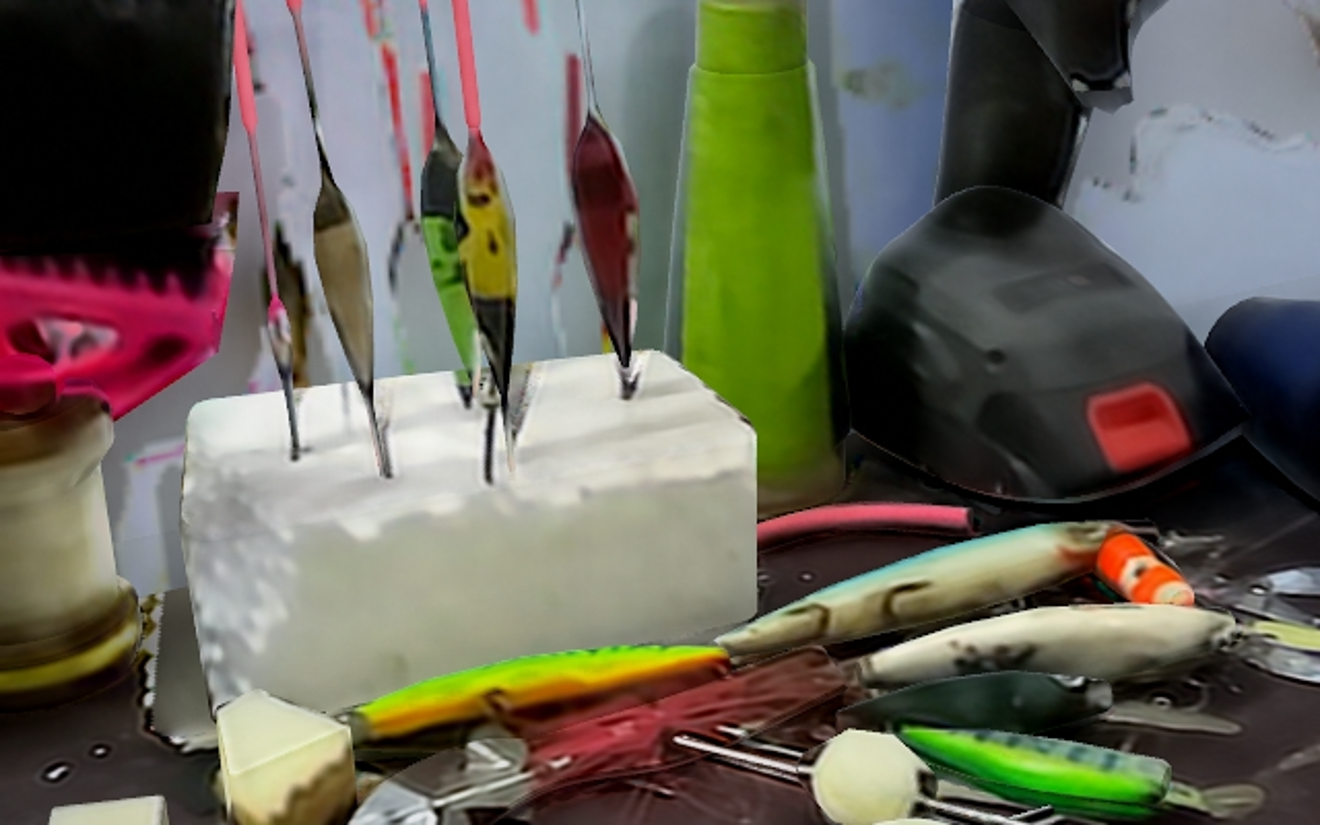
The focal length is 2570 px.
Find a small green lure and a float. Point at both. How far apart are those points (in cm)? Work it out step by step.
Small green lure: at (1102, 768), depth ≈ 60.9 cm
Float: at (487, 227), depth ≈ 64.5 cm
Difference in the image plane ≈ 19.7 cm
Depth difference = 64.5 − 60.9 = 3.6 cm
Total distance = √(difference in the image plane² + depth difference²) = √(19.7² + 3.6²) = 20.0 cm
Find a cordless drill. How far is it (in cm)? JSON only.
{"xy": [955, 320], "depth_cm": 74.6}
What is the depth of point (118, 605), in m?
0.70
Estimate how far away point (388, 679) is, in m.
0.68
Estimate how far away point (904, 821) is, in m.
0.59
